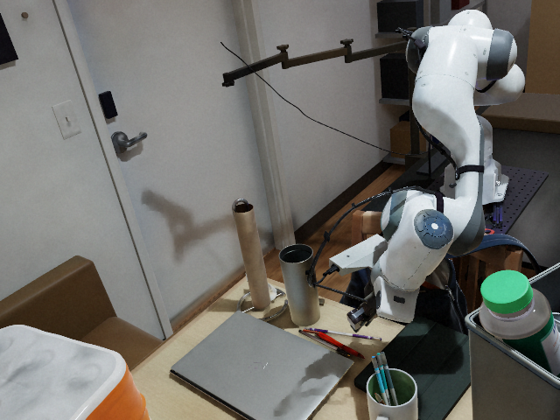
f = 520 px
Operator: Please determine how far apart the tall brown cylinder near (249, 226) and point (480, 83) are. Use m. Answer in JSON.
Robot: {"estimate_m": 0.67}
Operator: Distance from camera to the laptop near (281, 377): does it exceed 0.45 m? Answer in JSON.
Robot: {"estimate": true}
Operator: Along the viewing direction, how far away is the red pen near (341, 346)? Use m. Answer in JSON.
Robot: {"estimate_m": 1.17}
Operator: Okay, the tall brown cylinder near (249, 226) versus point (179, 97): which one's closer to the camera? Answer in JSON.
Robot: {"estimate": "tall brown cylinder near (249, 226)"}
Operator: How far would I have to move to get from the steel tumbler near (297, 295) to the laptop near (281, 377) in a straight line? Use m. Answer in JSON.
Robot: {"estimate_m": 0.19}
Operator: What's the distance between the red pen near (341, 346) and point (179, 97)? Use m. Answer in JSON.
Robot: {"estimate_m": 1.45}
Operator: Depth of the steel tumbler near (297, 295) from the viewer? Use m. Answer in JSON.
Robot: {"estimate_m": 1.21}
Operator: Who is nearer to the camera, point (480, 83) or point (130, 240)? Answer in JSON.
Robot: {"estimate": "point (480, 83)"}
